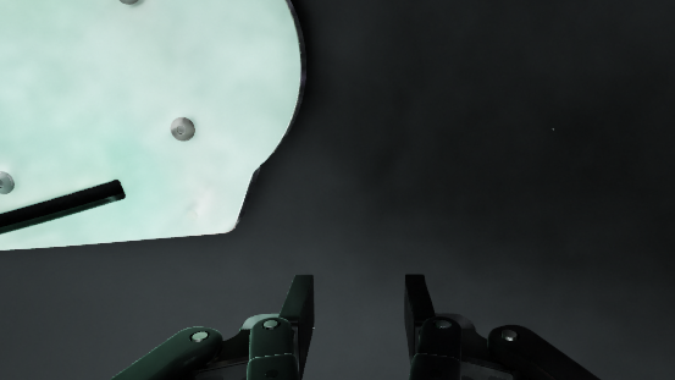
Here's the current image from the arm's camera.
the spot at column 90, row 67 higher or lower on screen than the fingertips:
higher
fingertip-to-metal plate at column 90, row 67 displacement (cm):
left by 13, up by 9, forward by 6
